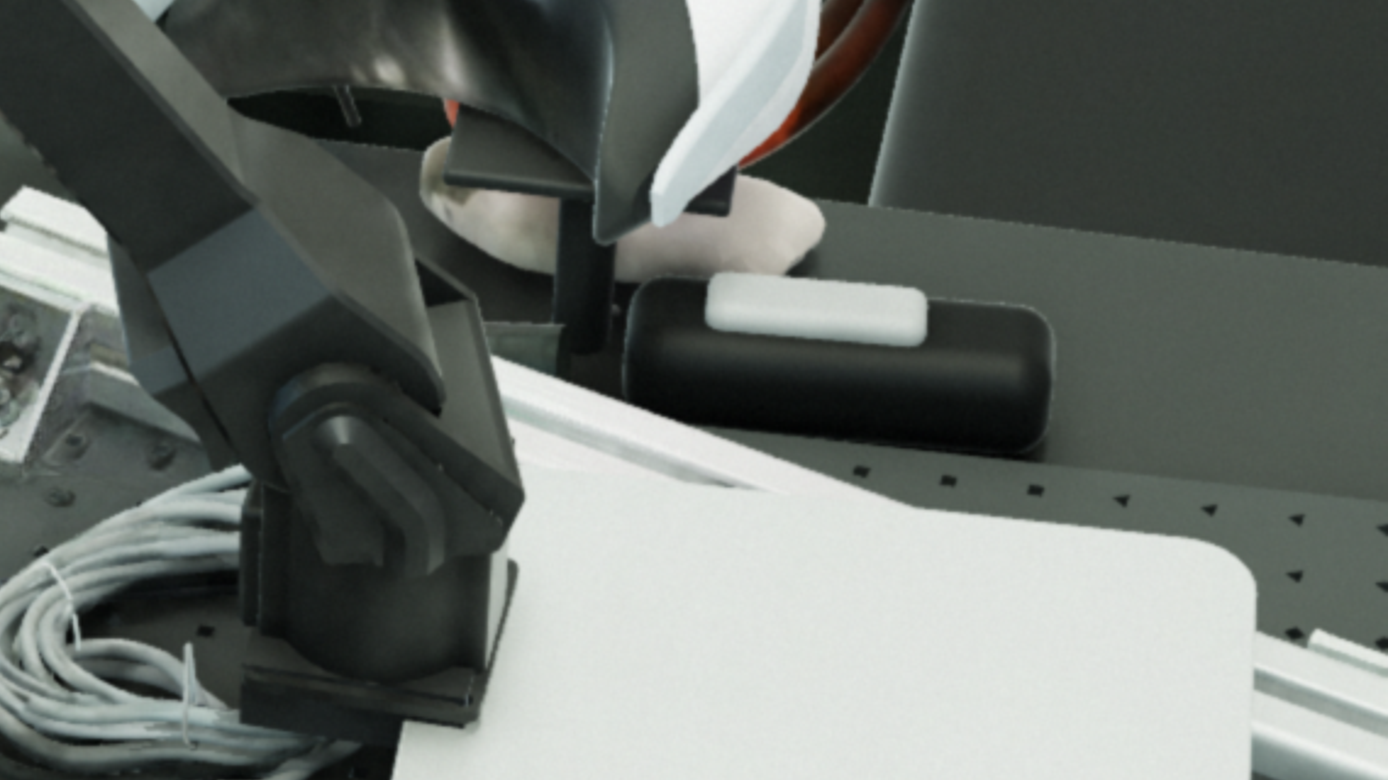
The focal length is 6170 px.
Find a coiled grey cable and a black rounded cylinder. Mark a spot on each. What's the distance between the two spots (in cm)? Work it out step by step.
Coiled grey cable: pixel (196, 749), depth ≈ 165.2 cm
Black rounded cylinder: pixel (823, 379), depth ≈ 180.9 cm
Offset across the image ≈ 20.1 cm
Depth offset = 180.9 - 165.2 = 15.7 cm
Distance = √(offset across the image² + depth offset²) = √(20.1² + 15.7²) = 25.5 cm
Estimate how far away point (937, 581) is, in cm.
169.6
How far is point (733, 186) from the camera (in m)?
1.818
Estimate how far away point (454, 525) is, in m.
1.588
